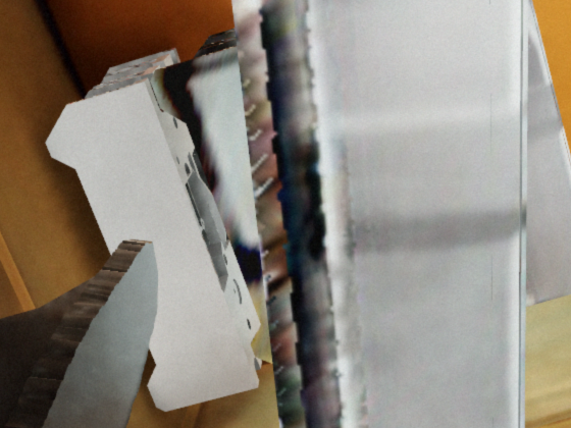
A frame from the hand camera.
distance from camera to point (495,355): 5 in
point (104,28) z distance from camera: 16 in
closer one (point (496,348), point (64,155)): point (496,348)
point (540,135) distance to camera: 13 in
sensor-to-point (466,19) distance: 5 in
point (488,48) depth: 5 in
